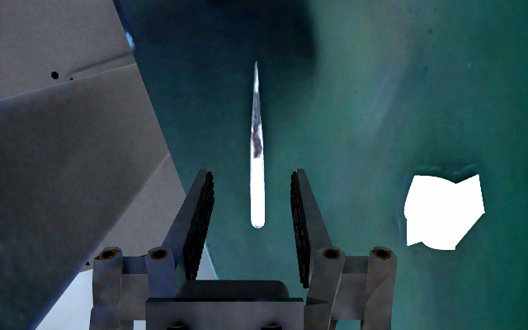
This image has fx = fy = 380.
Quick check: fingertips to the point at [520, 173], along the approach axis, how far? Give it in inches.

2.6 in

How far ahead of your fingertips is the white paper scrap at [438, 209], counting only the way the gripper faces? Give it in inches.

2.5 in

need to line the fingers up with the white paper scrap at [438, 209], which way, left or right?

Right

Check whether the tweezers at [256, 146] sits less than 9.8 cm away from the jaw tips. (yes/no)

Yes

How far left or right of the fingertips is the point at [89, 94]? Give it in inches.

Left 6.5 in

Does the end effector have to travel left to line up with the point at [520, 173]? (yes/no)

No

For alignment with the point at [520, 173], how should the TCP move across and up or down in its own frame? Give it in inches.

Right 8.0 in, then down 0.9 in

